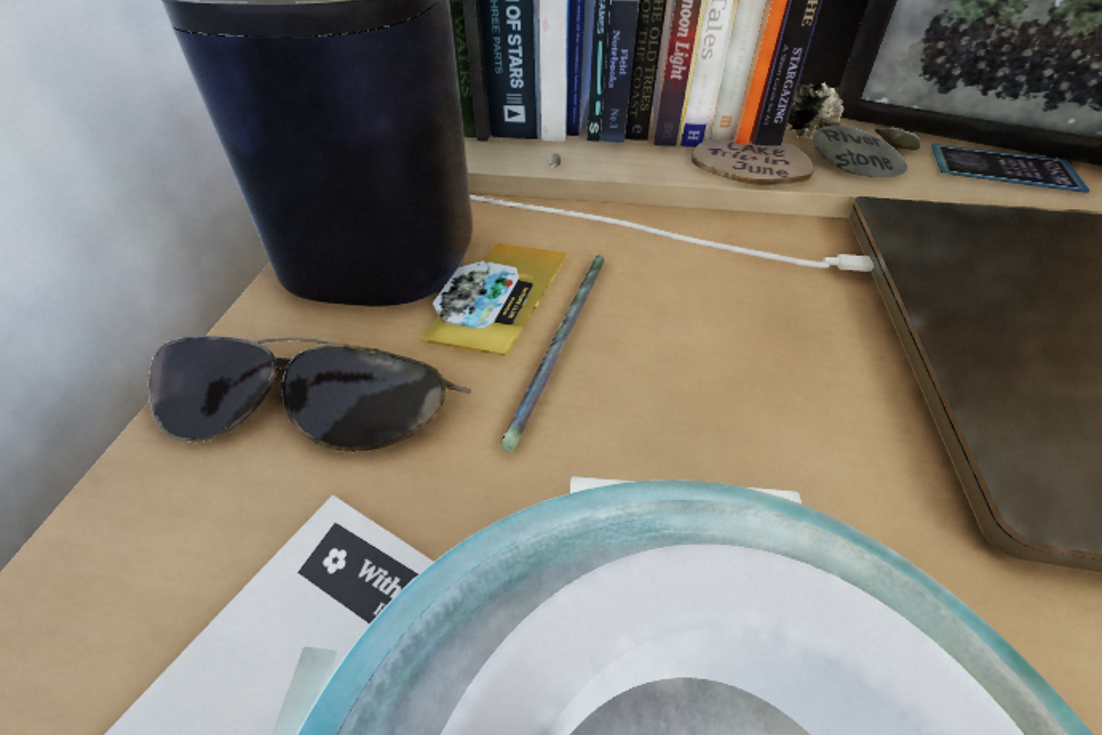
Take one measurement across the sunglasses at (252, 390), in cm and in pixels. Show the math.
True size ≈ 14.4 cm
Edges: (148, 384), (443, 401)
Size in the image = √((443 - 148)² + (401 - 384)²) = 295 px
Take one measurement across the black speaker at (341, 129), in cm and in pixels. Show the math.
True size ≈ 12.2 cm
Edges: (220, 143), (461, 116)
Size in the image = √((461 - 220)² + (143 - 116)²) = 243 px
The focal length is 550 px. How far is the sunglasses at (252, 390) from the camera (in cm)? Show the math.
Depth = focal length · true size / size in the image = 550 · 14.4 / 295 = 26.8 cm
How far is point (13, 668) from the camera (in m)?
0.187
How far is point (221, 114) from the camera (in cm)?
25.9
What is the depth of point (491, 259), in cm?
35.7
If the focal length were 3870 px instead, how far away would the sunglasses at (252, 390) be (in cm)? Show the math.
Depth = focal length · true size / size in the image = 3870 · 14.4 / 295 = 188.9 cm
